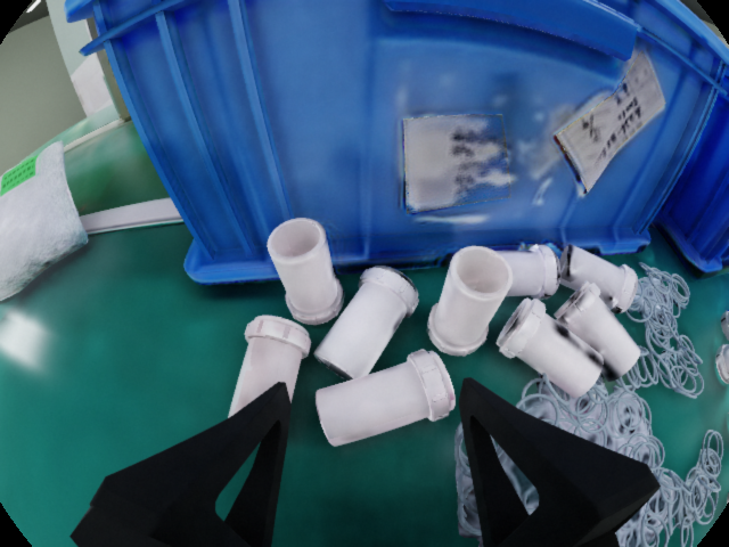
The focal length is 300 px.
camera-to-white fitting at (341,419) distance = 4 in
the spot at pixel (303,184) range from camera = 5 in
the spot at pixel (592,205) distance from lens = 6 in
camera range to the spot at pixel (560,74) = 3 in
